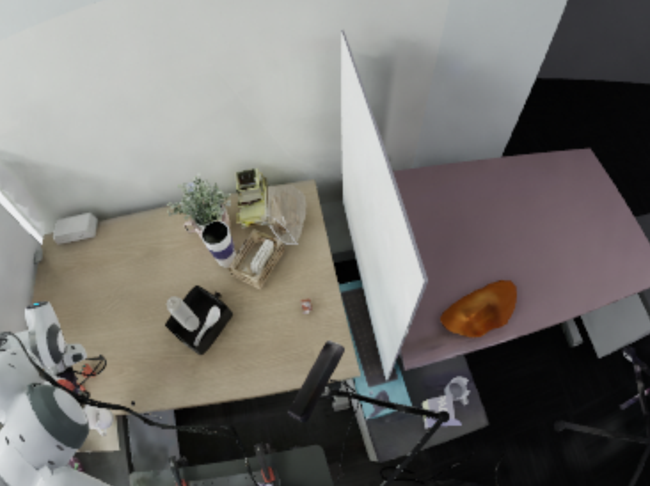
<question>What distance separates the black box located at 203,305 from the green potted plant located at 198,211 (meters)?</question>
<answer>0.30</answer>
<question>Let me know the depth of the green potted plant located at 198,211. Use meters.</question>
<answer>1.28</answer>
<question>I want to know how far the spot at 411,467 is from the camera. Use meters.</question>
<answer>1.60</answer>
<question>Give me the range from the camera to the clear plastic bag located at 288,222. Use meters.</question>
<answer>1.29</answer>
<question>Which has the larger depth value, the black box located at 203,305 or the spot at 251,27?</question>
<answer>black box located at 203,305</answer>
